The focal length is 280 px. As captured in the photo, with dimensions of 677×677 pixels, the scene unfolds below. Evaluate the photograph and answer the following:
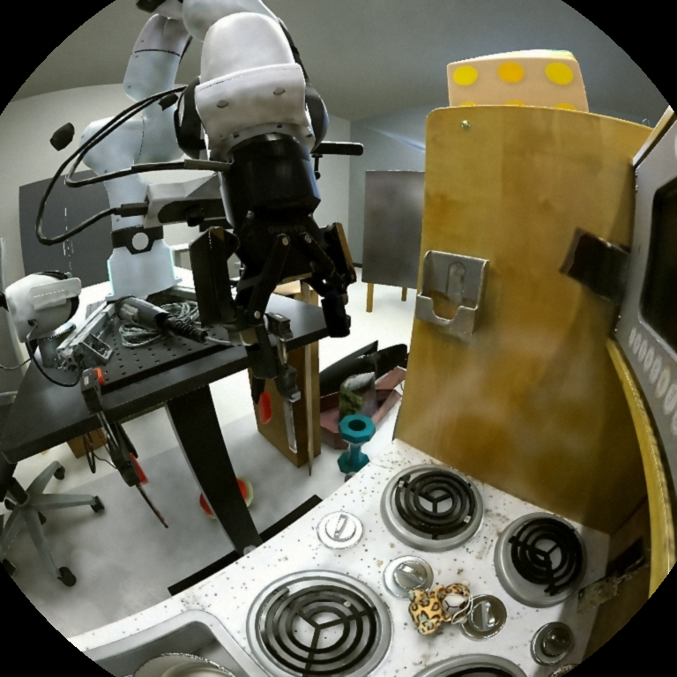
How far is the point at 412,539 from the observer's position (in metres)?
0.24

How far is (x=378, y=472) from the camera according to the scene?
1.159ft

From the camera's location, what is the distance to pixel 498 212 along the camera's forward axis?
22.9 cm

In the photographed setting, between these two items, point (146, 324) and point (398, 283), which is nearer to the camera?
point (146, 324)

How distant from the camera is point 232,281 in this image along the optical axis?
75.4cm

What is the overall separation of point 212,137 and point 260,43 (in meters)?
0.10

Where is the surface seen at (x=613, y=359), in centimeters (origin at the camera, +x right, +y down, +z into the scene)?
(23.0, 1.7, 15.3)

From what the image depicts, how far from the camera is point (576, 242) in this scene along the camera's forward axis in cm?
18.3

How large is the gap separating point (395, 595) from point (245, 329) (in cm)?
28.2

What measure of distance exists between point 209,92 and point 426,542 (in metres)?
0.42

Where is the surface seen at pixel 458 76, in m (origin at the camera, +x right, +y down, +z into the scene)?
(0.153, -0.334, 0.219)

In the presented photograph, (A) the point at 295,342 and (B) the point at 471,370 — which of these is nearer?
(B) the point at 471,370

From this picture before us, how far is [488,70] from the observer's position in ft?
0.63

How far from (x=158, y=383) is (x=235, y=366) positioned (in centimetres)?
10.8

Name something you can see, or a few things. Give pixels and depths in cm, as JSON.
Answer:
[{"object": "chair", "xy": [55, 465], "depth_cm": 65.8}, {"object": "teal stand", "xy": [350, 430], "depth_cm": 93.5}, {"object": "leopard print toy", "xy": [436, 611], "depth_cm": 15.2}, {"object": "white vr headset", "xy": [51, 306], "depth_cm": 24.3}]

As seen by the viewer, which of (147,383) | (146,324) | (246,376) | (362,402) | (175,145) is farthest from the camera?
(246,376)

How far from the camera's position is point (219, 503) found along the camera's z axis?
480mm

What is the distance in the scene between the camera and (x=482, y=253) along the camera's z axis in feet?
0.84
